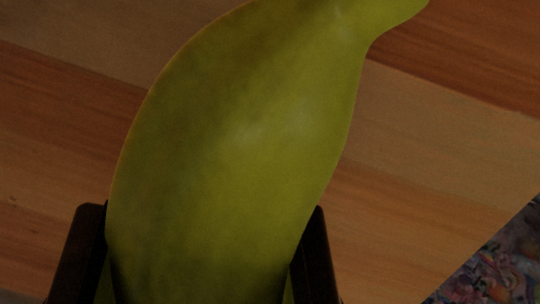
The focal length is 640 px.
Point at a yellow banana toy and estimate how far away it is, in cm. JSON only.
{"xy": [298, 62], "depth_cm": 7.7}
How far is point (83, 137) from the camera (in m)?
0.17
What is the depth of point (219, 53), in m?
0.08
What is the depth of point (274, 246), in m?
0.09
